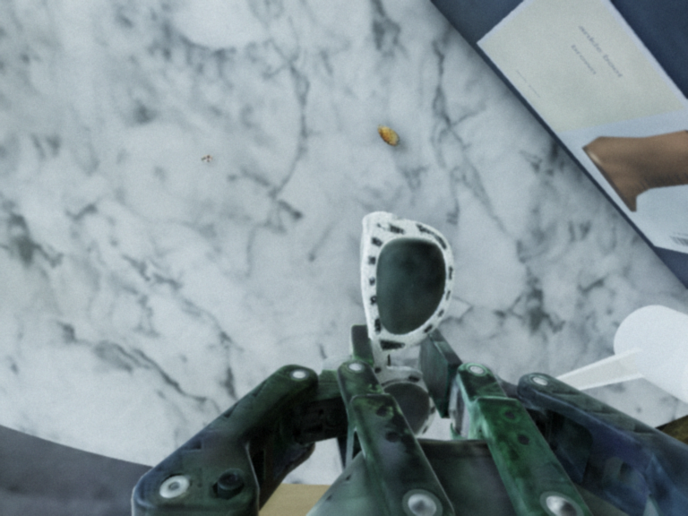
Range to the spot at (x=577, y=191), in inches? 8
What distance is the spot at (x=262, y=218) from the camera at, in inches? 8
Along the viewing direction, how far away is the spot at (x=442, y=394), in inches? 5
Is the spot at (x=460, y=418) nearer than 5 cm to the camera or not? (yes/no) No
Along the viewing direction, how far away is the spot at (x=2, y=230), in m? 0.20
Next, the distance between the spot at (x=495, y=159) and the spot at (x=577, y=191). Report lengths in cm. 5
